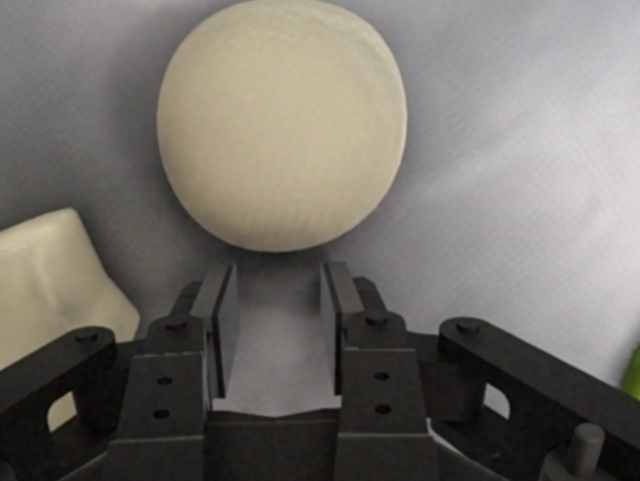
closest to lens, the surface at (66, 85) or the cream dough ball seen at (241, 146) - The cream dough ball seen at (241, 146).
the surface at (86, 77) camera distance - 141mm.
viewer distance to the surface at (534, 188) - 159mm.
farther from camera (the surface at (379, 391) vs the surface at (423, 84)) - The surface at (423, 84).
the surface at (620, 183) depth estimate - 160mm.
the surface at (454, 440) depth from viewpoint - 108mm.
